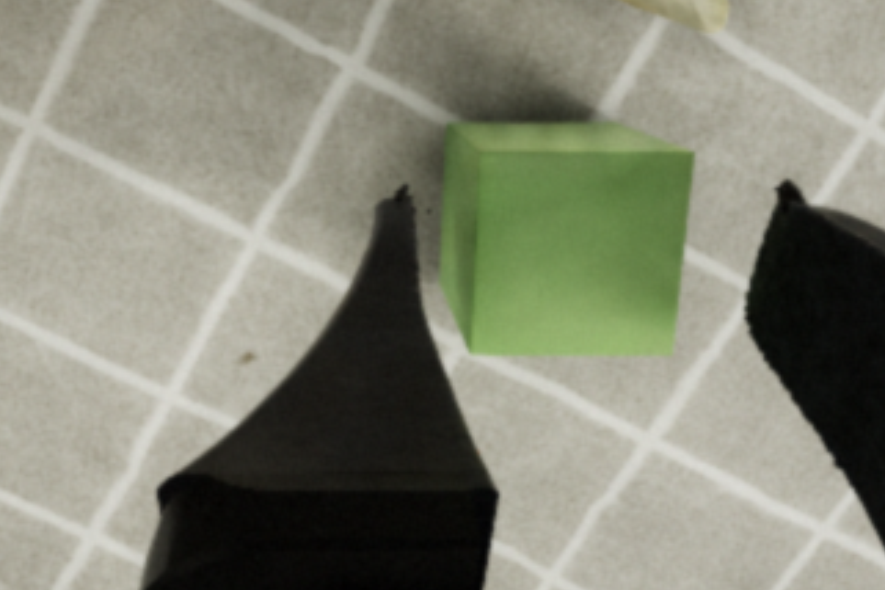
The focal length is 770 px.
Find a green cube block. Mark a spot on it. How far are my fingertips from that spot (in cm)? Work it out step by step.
Where the fingertips would meet: pixel (583, 246), depth ≈ 12.3 cm
Green cube block: pixel (558, 243), depth ≈ 12.0 cm
Ahead = object depth - fingertip depth = 12.0 - 12.3 = -0.3 cm
Right of the fingertips ≈ -0.5 cm
Down from the fingertips ≈ -0.1 cm
Total distance = √(ahead² + right² + down²) = √((-0.3)² + (-0.5)² + (-0.1)²) = 0.6 cm
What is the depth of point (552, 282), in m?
0.12
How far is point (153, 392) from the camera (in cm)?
16.1
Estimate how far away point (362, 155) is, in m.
0.15
